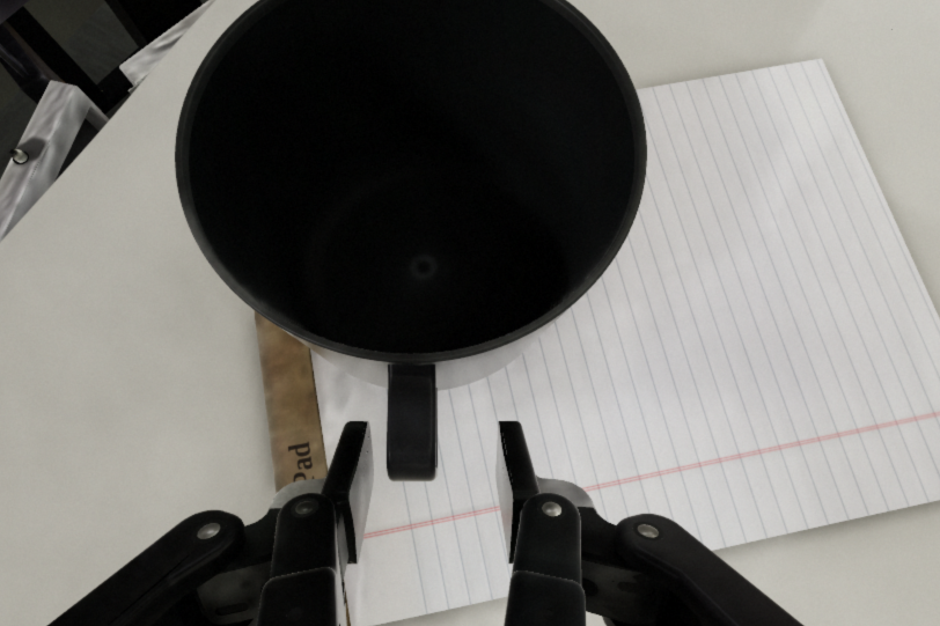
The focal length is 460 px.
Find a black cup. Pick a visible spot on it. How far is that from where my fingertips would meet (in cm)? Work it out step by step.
Where the fingertips would meet: pixel (434, 445), depth ≈ 14.7 cm
Black cup: pixel (502, 166), depth ≈ 20.7 cm
Forward = object depth - fingertip depth = 20.7 - 14.7 = 6.0 cm
Right of the fingertips ≈ 2.9 cm
Down from the fingertips ≈ -11.5 cm
Straight-line distance = √(forward² + right² + down²) = √(6.0² + 2.9² + (-11.5)²) = 13.3 cm
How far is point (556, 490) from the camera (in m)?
0.113
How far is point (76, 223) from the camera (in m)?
0.221
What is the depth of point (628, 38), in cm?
24.5
